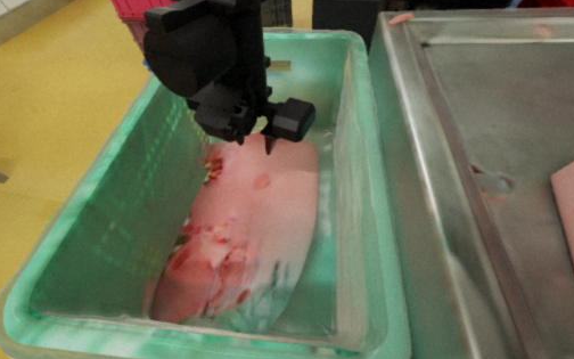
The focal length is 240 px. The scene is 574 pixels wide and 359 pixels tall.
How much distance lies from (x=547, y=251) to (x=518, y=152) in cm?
9.0

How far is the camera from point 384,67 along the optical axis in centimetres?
28.8

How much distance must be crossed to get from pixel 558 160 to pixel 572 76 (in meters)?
0.138

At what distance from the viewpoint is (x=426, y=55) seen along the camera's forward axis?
29.6cm

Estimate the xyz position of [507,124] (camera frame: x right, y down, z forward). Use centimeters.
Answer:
(21.1, -5.2, 22.6)

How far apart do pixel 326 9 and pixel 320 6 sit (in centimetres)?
1.4

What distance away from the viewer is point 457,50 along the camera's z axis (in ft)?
0.977

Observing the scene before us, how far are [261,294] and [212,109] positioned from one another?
29.0 cm

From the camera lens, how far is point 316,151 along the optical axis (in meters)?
0.543

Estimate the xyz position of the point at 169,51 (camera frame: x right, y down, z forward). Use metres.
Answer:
(-0.097, -0.105, 0.194)

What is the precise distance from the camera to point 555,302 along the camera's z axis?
14.5 cm

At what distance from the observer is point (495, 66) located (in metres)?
0.276

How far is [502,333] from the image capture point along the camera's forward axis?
12.3cm

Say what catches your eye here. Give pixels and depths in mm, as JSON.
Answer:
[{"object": "green basket", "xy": [268, 344], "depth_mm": 189}]

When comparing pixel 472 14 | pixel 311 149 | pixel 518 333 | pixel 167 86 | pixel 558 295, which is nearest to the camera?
pixel 518 333

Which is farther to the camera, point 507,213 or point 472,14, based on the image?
point 472,14

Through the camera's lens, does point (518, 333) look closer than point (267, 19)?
Yes

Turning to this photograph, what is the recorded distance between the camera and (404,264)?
0.202m
